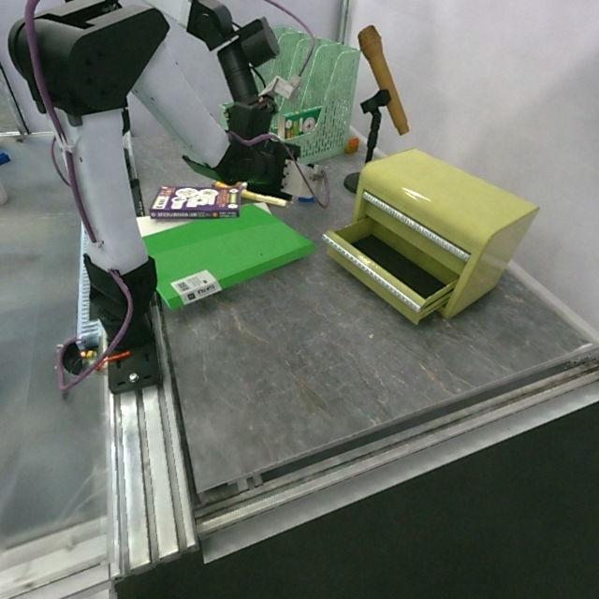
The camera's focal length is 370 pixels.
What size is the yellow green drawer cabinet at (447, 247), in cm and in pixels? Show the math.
Physical span ~ 31.9 cm
Opposite edges: (356, 193), (499, 278)
Span in the image = sqrt((499 - 356)**2 + (278 - 193)**2) = 166 px
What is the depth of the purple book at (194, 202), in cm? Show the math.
Physical span ~ 19.7 cm
Opposite edges: (152, 202), (240, 202)
Span in the image = 240 - 152 = 88 px
Depth = focal length * physical span / span in the image = 370 * 19.7 / 88 = 82.8 cm
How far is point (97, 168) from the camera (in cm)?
40.3
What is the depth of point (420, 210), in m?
0.64
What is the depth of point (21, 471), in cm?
45.6
